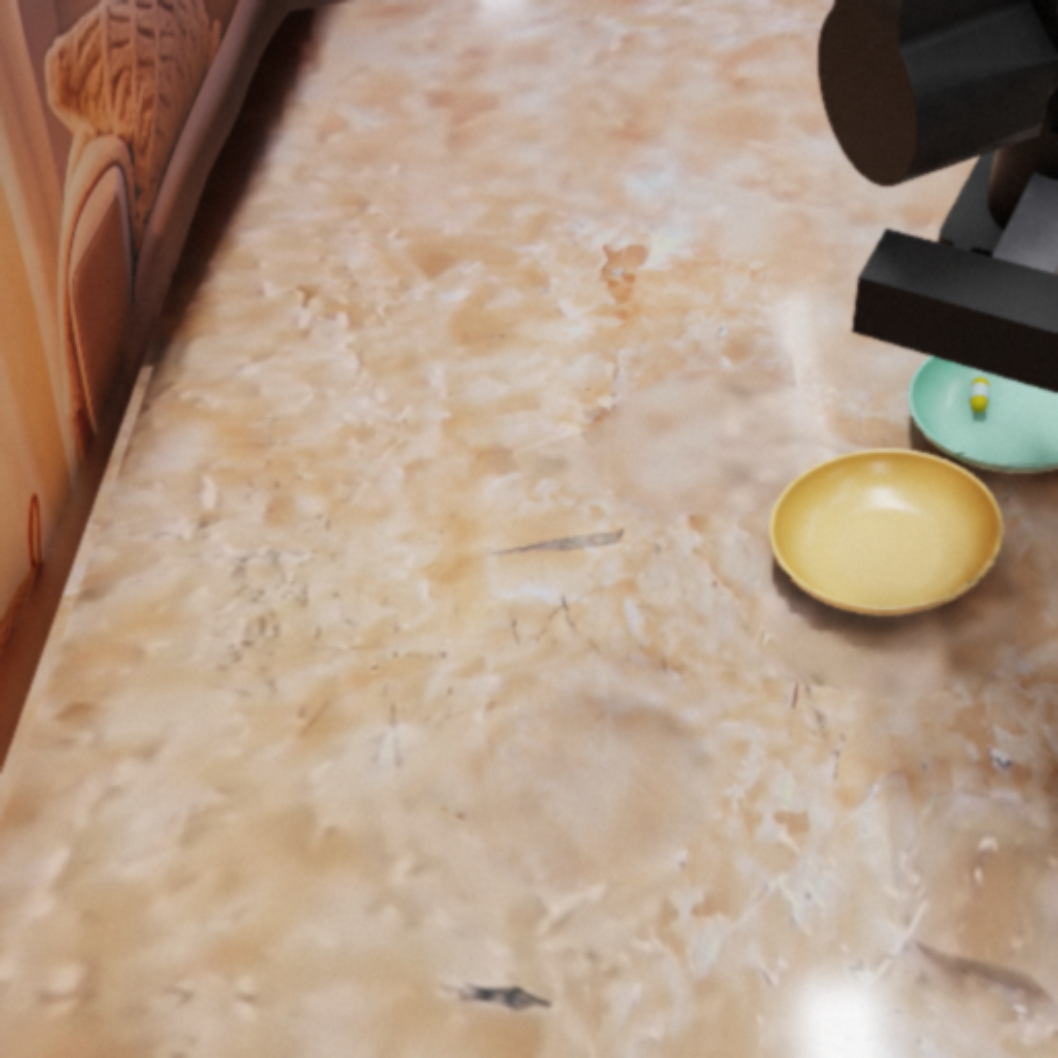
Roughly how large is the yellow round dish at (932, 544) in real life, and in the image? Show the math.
Actual size ≈ 9.9 cm
Edge pixels: (768, 532), (1003, 532)
Size in the image = 1003 - 768 = 235 px
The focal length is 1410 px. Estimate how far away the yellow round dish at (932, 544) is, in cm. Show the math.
Depth = focal length * actual size / size in the image = 1410 * 9.9 / 235 = 59.4 cm
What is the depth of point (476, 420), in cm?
74.5
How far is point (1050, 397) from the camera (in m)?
0.673
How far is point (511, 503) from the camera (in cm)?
69.4
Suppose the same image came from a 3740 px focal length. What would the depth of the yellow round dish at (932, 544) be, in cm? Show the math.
Depth = focal length * actual size / size in the image = 3740 * 9.9 / 235 = 157.6 cm
